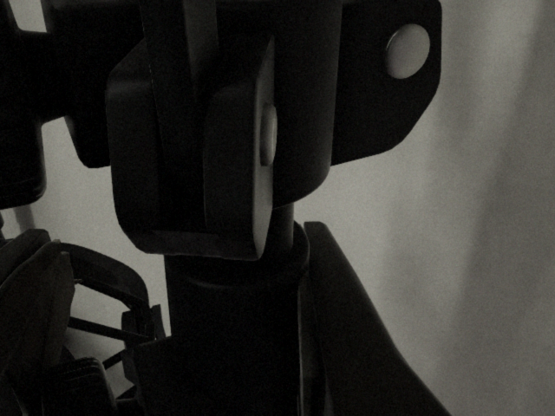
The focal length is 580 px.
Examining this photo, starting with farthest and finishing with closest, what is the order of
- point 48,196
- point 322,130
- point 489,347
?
point 48,196
point 489,347
point 322,130

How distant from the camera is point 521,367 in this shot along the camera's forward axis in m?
0.151

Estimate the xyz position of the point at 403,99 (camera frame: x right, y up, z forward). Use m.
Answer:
(0.014, 0.012, 0.065)

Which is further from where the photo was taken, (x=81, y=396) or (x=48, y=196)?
(x=48, y=196)

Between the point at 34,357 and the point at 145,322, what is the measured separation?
2.86 inches

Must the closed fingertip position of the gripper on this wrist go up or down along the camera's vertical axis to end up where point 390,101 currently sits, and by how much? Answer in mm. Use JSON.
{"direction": "up", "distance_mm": 20}

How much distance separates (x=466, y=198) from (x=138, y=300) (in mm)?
88

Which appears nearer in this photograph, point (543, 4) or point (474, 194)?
point (543, 4)

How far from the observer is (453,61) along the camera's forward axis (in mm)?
129

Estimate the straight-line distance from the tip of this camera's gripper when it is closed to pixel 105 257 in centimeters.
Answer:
9.3

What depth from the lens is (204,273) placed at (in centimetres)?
6.6

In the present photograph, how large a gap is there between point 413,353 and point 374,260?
31 millimetres

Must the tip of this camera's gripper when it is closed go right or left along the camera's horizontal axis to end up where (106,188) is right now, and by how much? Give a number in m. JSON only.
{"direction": "left", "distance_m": 0.062}

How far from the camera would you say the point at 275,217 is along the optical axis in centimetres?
6.4

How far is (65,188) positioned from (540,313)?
22.9 centimetres

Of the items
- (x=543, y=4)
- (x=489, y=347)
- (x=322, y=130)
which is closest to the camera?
(x=322, y=130)

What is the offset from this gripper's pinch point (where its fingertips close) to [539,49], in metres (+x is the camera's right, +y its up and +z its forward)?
(0.067, 0.040, 0.027)

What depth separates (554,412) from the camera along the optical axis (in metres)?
0.150

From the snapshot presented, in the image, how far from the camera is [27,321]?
7.4 cm

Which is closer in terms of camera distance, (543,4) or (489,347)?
(543,4)

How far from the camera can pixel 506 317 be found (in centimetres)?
14.8

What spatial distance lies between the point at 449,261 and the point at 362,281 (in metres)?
0.032

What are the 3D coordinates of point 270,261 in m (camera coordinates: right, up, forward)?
(-0.001, -0.006, 0.067)

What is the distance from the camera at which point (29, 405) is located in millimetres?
77

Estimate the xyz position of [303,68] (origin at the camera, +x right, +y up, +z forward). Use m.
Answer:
(0.002, 0.012, 0.051)

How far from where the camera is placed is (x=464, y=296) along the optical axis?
0.505 ft

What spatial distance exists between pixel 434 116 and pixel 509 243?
35 millimetres
